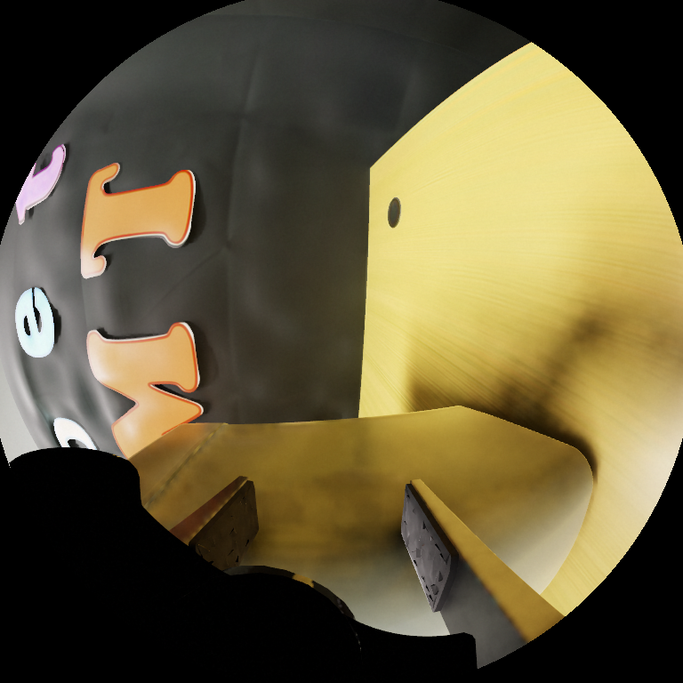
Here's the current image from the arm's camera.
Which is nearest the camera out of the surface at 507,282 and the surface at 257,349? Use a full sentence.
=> Of the two, the surface at 507,282 and the surface at 257,349, the one nearest the camera is the surface at 507,282.
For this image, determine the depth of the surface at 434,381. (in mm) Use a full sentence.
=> Seen from the camera, the surface at 434,381 lies at a depth of 320 mm.
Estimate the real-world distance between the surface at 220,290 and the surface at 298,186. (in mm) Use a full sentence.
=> As the crow flies, the surface at 220,290 to the surface at 298,186 is 280 mm.
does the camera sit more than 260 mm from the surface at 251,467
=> no
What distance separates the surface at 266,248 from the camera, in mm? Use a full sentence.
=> The image puts the surface at 266,248 at a depth of 462 mm.
